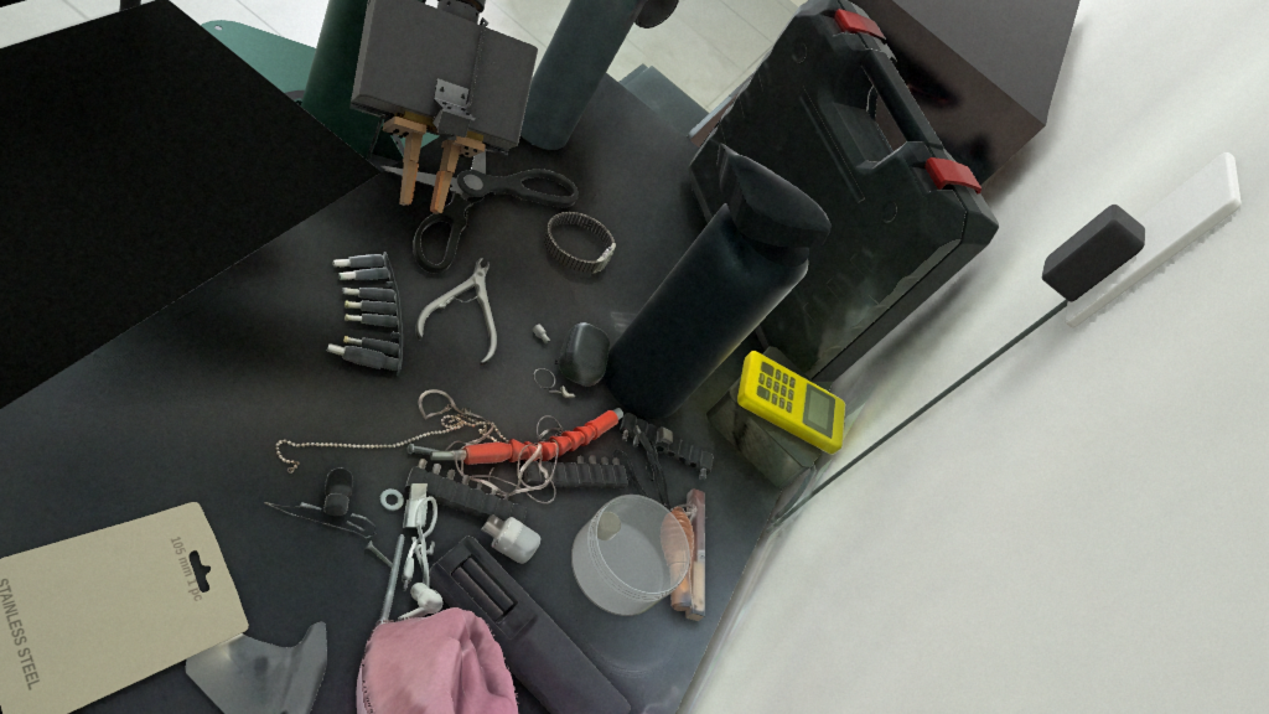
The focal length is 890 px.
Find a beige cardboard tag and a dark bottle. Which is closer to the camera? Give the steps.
Beige cardboard tag: pixel (84, 622), depth ≈ 50.3 cm
Dark bottle: pixel (646, 376), depth ≈ 75.3 cm
Depths: 50.3 < 75.3
Closer: beige cardboard tag
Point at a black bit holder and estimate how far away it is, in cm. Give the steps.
Location: (486, 507)
Opposite edges: (409, 473), (525, 515)
Span in the image = √((525 - 409)² + (515 - 473)²) = 123 px
True span ≈ 9.0 cm
Depth = focal length · true span / span in the image = 890 · 9.0 / 123 = 65.1 cm
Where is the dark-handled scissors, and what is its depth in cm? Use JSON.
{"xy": [474, 190], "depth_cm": 84.0}
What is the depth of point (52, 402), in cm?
56.5
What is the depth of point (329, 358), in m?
0.678
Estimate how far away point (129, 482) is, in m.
0.559
